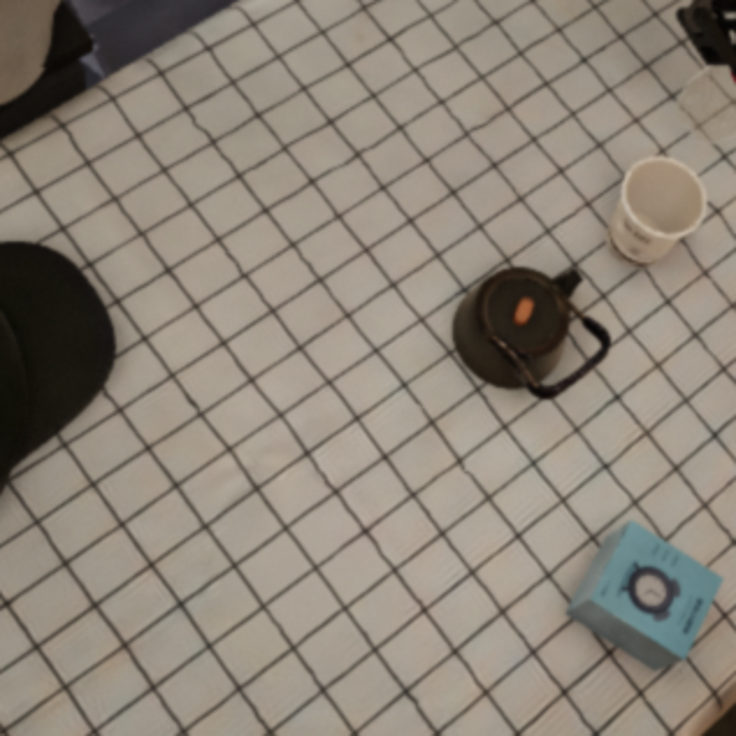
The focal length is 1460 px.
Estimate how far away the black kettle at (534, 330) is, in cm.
120.7
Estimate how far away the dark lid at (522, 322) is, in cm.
122.7
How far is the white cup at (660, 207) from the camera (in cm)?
130.6
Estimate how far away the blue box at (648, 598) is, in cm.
116.8
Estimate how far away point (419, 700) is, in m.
1.088
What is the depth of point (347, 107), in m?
1.280
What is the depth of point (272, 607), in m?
1.090
